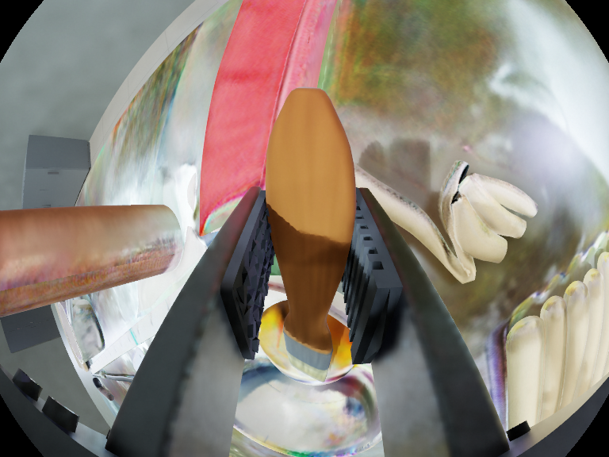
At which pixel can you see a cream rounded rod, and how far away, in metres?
[557, 325], 0.097 metres

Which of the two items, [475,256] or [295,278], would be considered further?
[475,256]

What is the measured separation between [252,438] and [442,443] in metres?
0.201

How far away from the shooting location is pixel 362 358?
1.69 inches

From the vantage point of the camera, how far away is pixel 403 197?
0.149 m

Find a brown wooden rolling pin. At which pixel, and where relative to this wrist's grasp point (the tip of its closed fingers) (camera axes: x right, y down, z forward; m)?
(104, 248), offset (-0.165, 0.018, 0.076)

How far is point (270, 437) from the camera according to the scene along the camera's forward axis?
14.1 centimetres

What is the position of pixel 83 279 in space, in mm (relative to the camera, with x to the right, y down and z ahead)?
(-175, 41, 129)

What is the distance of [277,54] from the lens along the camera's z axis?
0.464ft

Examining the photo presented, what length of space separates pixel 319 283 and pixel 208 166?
0.458 feet

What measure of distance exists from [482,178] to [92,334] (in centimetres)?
72.5

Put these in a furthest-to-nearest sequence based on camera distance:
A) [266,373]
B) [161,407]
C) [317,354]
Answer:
[266,373] > [317,354] > [161,407]

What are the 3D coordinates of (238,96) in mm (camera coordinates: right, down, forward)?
(-48, -97, 152)

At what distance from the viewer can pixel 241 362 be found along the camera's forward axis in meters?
0.041

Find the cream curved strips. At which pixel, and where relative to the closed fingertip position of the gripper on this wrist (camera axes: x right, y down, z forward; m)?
(476,234), offset (0.106, 0.005, 0.052)

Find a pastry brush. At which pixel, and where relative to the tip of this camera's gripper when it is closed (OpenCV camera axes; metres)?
[299, 197], offset (-0.002, -0.005, -0.021)

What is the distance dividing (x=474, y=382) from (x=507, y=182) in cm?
17.1

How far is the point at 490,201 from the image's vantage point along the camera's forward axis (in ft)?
0.402

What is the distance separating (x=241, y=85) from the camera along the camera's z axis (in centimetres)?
15.0

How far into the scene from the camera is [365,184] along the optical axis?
0.155m

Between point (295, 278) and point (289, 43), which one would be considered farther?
point (289, 43)
